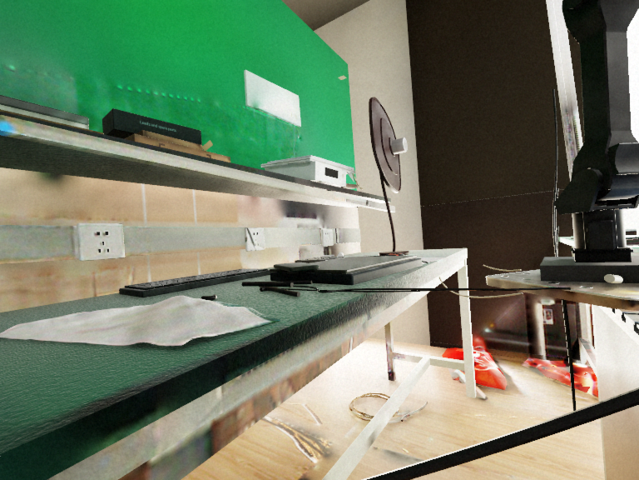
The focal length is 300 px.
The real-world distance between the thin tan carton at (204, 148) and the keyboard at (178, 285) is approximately 33 cm.
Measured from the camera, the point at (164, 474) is 22 cm away.
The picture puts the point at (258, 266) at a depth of 119 cm.
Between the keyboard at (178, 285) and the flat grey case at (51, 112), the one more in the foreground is the flat grey case.
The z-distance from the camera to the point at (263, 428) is 138 cm.
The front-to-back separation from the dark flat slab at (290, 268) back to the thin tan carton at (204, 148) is 10 cm.
